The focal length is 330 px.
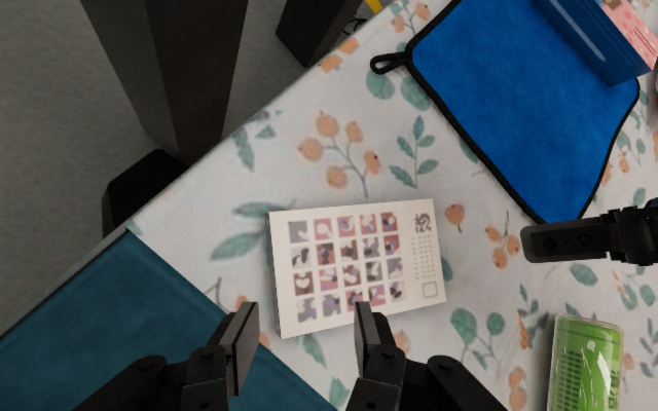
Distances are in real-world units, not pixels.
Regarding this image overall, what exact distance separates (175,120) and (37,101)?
1.719 ft

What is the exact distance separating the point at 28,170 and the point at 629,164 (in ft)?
3.865

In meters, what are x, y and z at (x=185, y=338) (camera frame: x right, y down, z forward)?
(-0.103, 0.095, 0.238)

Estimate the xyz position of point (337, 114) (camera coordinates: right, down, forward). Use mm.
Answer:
(8, -82, 298)

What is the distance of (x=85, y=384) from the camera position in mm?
214

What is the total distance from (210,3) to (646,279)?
0.636 m

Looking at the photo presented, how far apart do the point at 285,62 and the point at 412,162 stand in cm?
87.6

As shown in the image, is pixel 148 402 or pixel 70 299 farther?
pixel 70 299

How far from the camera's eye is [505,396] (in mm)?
332

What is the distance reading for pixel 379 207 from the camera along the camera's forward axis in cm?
28.3

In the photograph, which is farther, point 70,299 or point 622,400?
point 622,400

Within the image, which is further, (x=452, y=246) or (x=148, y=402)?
(x=452, y=246)

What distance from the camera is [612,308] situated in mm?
407

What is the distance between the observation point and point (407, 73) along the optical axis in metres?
0.332

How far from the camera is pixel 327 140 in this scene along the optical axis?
0.292 m

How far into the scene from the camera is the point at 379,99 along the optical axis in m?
0.316

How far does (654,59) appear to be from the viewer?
400mm
